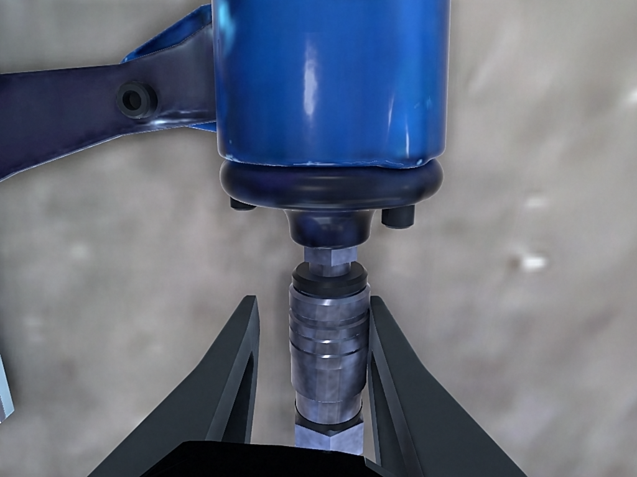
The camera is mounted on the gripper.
- the spot at 267,287 depth estimate: 16 cm
- larger camera distance the spot at 101,145 or the spot at 318,167: The spot at 101,145
- the blue nail gun at 319,132 camera range: 9 cm
- measured distance the blue nail gun at 319,132 to the spot at 101,145: 9 cm
- range to the spot at 565,199: 15 cm
- distance camera to the spot at 167,195: 15 cm
- the spot at 196,222 camera distance: 15 cm
